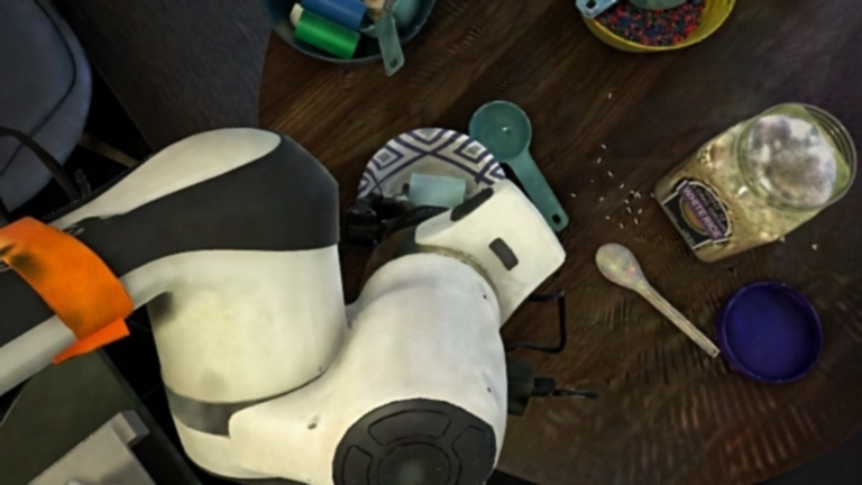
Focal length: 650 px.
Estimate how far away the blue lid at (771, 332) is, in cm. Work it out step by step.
True span ≈ 10.1 cm
Edge pixels: (716, 332), (822, 332)
Span in pixels = 822 - 716 = 106 px
Depth = focal length · true span / span in pixels = 650 · 10.1 / 106 = 61.9 cm
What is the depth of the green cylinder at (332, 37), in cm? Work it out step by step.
True span ≈ 6.0 cm
Edge pixels: (297, 22), (355, 48)
Span in pixels = √((355 - 297)² + (48 - 22)²) = 64 px
Depth = focal length · true span / span in pixels = 650 · 6.0 / 64 = 60.9 cm
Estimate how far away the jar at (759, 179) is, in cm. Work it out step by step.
True span ≈ 10.0 cm
Edge pixels: (729, 128), (791, 231)
Span in pixels = √((791 - 729)² + (231 - 128)²) = 120 px
Depth = focal length · true span / span in pixels = 650 · 10.0 / 120 = 54.2 cm
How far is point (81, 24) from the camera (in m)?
1.396
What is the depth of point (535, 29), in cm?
70.4
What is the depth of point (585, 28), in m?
0.706
